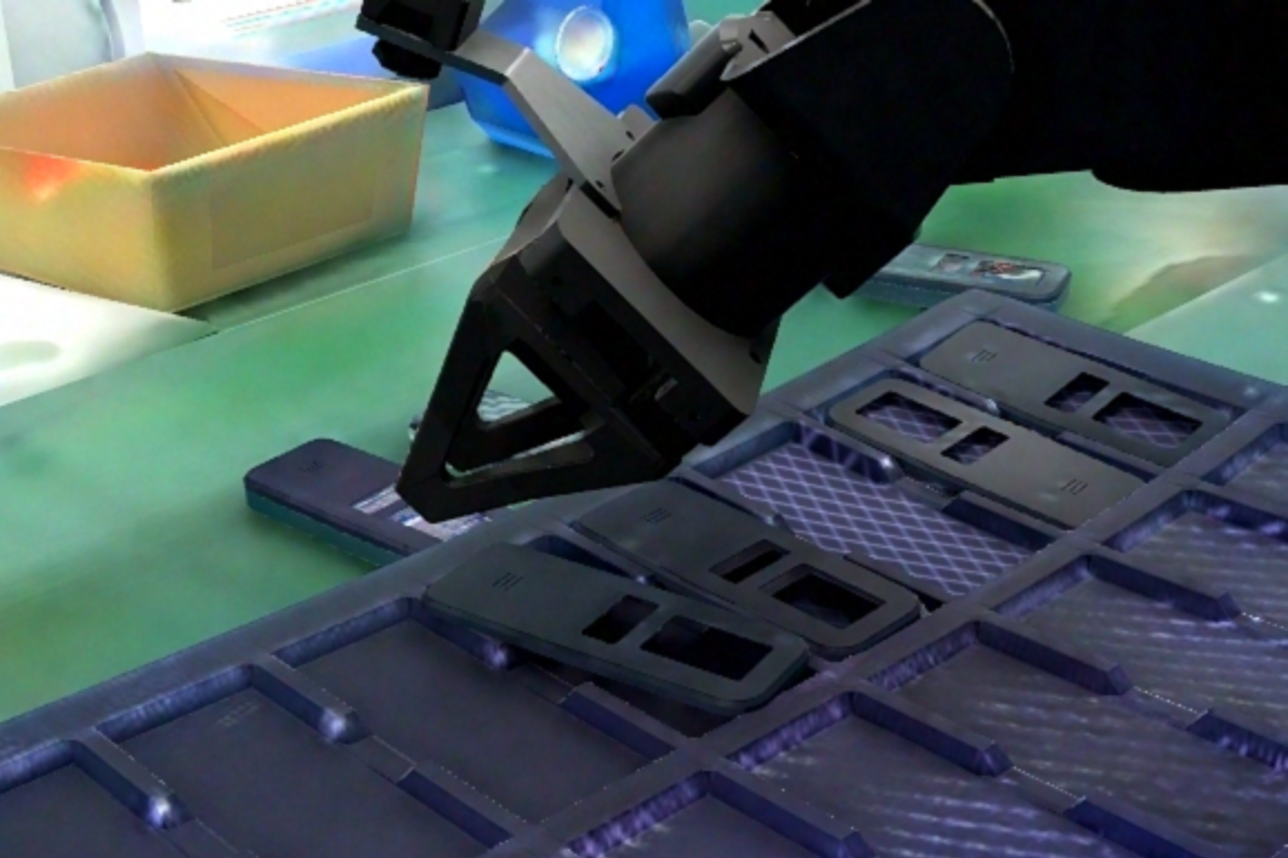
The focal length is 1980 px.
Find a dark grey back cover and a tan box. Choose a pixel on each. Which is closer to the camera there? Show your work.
Dark grey back cover: pixel (1023, 362), depth ≈ 75.4 cm
Tan box: pixel (105, 159), depth ≈ 114.5 cm
Comparison: 75.4 < 114.5
Closer to the camera: dark grey back cover
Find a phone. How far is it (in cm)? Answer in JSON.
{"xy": [344, 540], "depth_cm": 73.6}
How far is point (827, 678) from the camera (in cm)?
57.0
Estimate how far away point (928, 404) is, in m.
0.732
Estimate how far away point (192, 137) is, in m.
1.183
